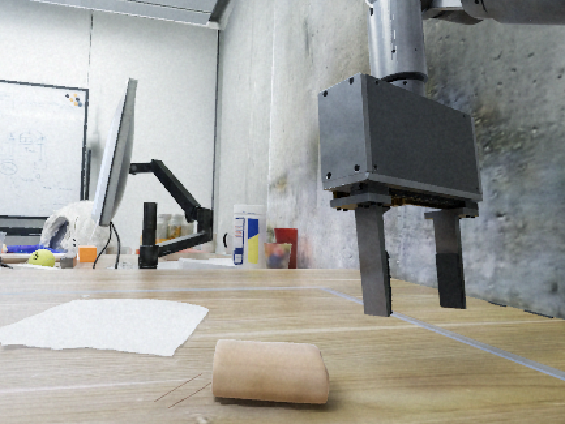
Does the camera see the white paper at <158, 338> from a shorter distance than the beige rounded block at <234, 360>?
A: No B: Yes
A
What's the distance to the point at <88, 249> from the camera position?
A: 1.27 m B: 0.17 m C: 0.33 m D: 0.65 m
A
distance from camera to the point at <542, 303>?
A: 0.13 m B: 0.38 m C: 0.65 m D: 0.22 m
C
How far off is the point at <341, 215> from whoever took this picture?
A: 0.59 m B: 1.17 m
B
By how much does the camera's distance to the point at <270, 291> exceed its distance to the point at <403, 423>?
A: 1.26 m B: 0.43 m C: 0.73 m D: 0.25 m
B
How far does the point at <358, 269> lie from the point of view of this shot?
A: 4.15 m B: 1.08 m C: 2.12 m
B
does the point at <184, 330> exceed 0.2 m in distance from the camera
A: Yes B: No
A
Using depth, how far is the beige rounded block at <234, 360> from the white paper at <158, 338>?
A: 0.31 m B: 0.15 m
B
